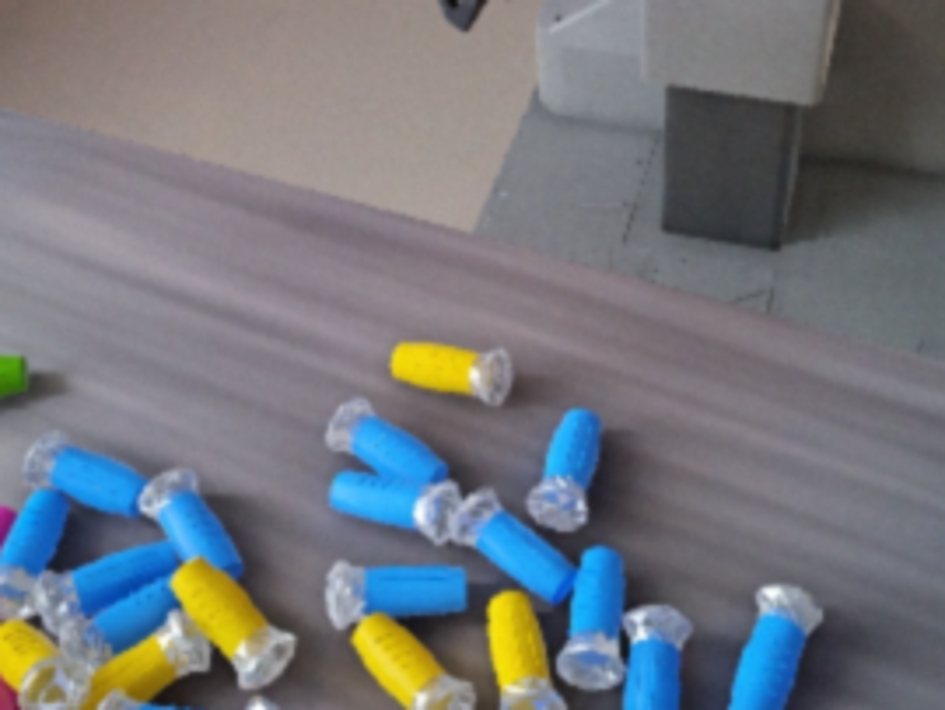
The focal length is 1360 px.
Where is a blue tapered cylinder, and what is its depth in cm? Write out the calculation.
Pixel: (442, 589)
Opposite edges: (326, 594), (465, 594)
Size in the image = 465 - 326 = 139 px
Actual size ~ 5.5 cm
Distance from the camera = focal length * actual size / size in the image = 1360 * 5.5 / 139 = 53.8 cm
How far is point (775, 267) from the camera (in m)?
1.36
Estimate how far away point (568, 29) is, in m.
1.46
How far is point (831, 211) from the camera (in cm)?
140.7
